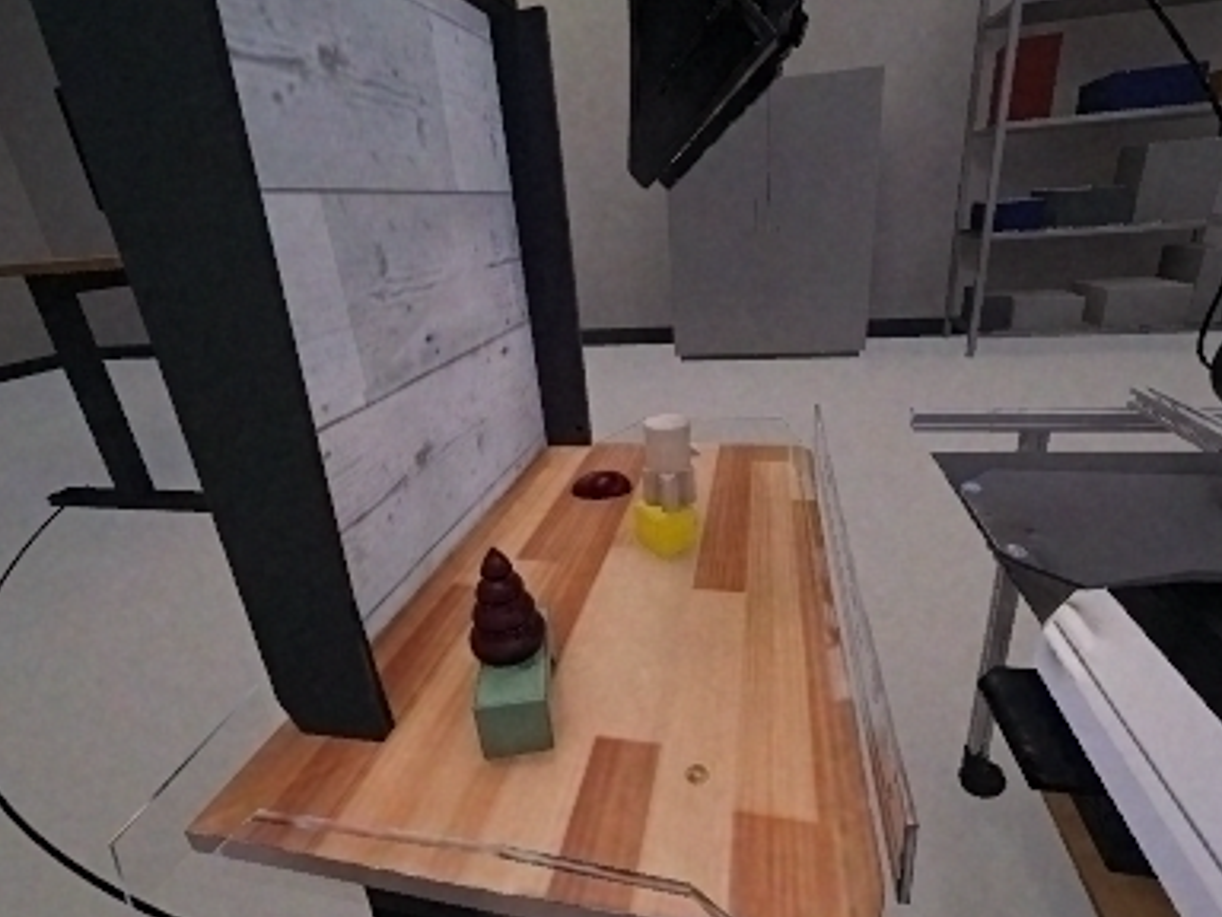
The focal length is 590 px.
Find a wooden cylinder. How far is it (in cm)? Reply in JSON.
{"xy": [669, 460], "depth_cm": 36.2}
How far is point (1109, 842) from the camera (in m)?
0.517
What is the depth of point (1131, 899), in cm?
50.2
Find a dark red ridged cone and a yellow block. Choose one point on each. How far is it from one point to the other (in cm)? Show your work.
Dark red ridged cone: pixel (494, 641), depth ≈ 25.1 cm
Yellow block: pixel (682, 536), depth ≈ 38.0 cm
Gap across the image ≈ 9.3 cm
Depth gap = 38.0 − 25.1 = 12.9 cm
Straight-line distance = √(gap across the image² + depth gap²) = √(9.3² + 12.9²) = 15.9 cm
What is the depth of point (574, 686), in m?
0.282
